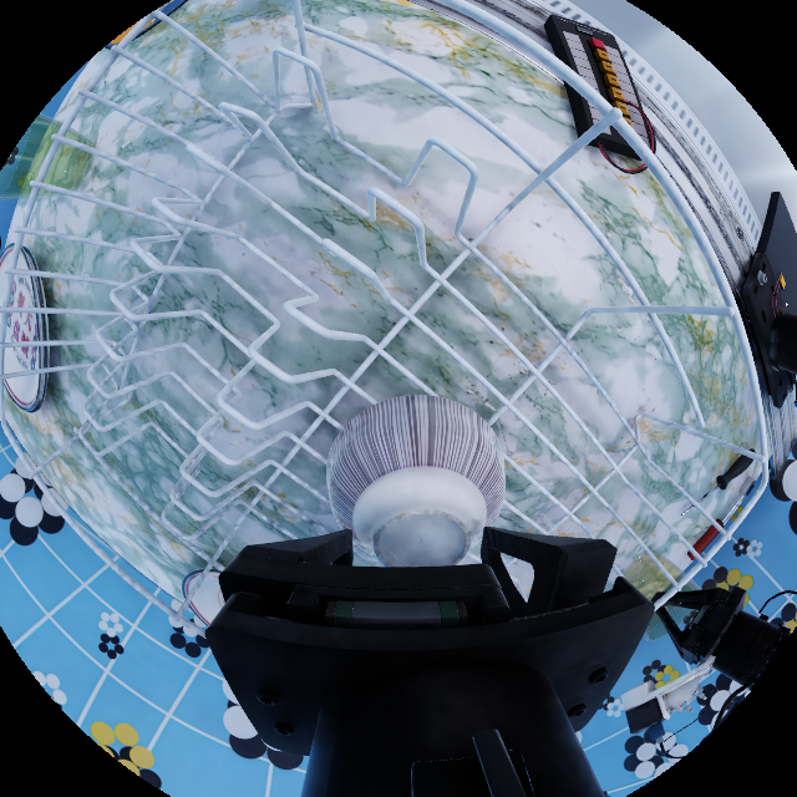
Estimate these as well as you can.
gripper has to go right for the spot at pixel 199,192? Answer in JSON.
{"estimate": false}
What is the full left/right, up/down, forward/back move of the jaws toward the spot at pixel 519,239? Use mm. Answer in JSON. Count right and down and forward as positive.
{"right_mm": 67, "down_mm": -170, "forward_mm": 38}
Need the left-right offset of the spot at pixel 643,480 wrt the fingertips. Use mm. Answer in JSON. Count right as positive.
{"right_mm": 224}
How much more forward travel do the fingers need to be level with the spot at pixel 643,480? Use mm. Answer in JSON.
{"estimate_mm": 85}
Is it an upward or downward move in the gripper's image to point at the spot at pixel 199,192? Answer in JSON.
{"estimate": "up"}
